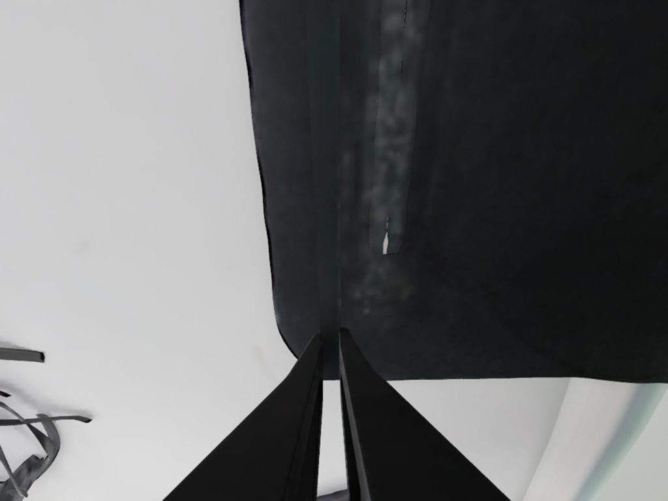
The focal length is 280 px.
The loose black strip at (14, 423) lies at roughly 162 mm from the camera.
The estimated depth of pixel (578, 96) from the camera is 109 mm.
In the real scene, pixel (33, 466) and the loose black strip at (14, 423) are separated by 58 mm, point to point.
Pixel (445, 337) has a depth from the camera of 159 mm.
